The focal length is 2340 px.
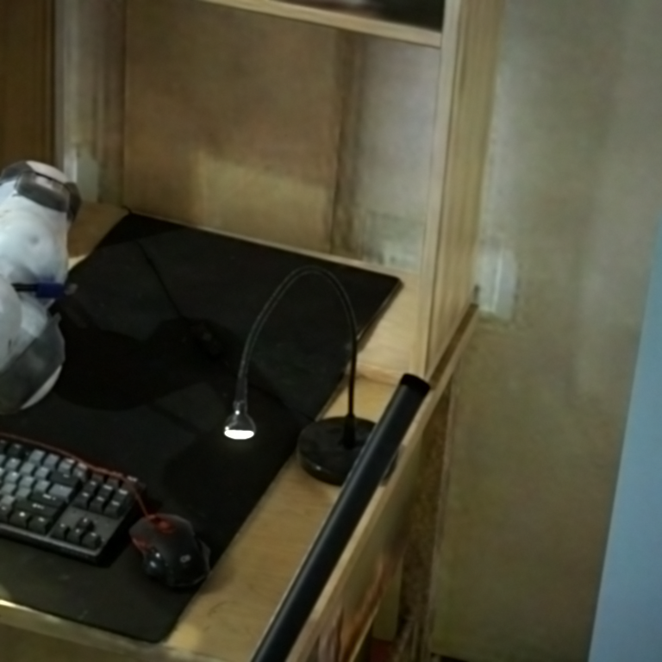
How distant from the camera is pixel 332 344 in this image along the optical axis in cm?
297.5

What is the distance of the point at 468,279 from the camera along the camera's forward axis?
308.0 cm

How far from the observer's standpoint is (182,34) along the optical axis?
308.1cm

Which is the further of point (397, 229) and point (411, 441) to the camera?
point (397, 229)

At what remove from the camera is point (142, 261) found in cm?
312.1

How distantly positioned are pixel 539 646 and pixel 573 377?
0.472 meters

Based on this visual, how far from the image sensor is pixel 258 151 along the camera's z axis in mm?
3134

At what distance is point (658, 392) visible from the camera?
1.565 metres

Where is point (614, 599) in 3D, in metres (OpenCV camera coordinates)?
(0.204, 0.193, 1.684)

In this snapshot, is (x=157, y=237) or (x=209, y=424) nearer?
(x=209, y=424)

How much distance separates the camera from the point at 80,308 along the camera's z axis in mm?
3030

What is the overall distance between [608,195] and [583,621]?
696 mm

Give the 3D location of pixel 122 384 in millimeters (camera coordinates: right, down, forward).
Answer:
(-259, 66, 2911)

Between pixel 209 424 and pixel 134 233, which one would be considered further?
pixel 134 233

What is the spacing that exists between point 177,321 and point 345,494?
1.131 metres

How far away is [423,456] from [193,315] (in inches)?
14.99

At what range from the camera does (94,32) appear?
3.164 meters
